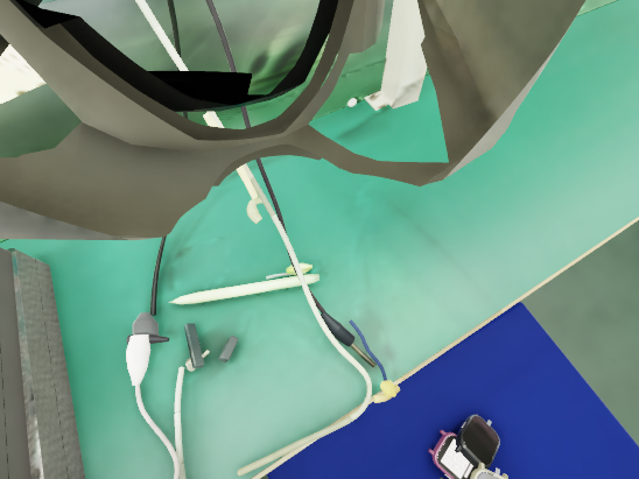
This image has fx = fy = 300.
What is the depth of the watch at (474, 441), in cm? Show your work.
Real size ≈ 4.6 cm
Edges: (458, 433), (496, 452)
Size in pixels = sqrt((496 - 458)^2 + (452 - 433)^2) = 42 px
Depth = focal length * real size / size in pixels = 300 * 4.6 / 42 = 32.9 cm
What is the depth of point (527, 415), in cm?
37.3
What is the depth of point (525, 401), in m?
0.379
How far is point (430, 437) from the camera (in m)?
0.358
